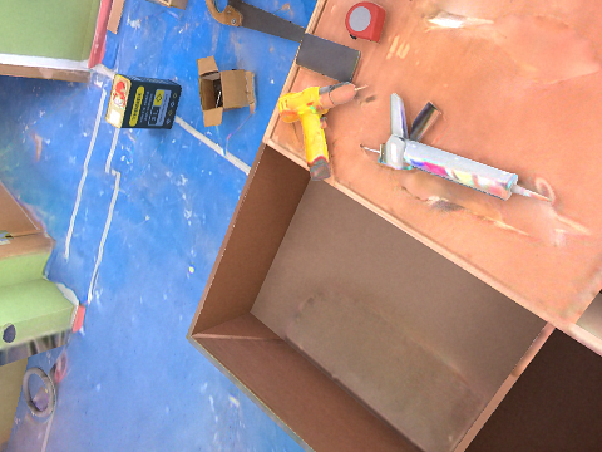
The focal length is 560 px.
The yellow cordless drill near (320, 99) has a depth from the camera of 1.26 meters.
The dark grey phone near (343, 70) has a depth from the camera of 1.27 meters.
Of the dark blue tin near (134, 107) and the grey caulk gun near (430, 162), the shallower in depth is the grey caulk gun.
The camera is separated from the surface at (432, 382) by 1.59 meters.
A straight line from the dark blue tin near (134, 107) to the yellow cordless drill near (320, 99) would be 0.85 meters long.
